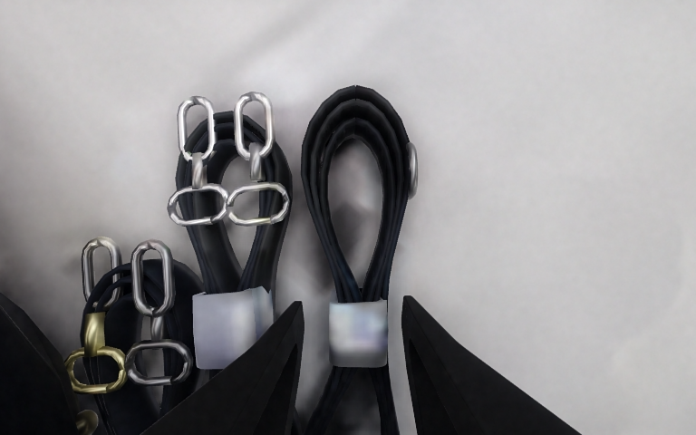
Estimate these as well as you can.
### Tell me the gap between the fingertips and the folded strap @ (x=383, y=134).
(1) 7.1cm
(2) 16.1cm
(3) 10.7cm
(1)

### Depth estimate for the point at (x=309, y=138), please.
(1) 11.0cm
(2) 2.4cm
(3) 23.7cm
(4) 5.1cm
(1)

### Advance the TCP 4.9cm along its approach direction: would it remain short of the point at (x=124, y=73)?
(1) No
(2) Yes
(2)

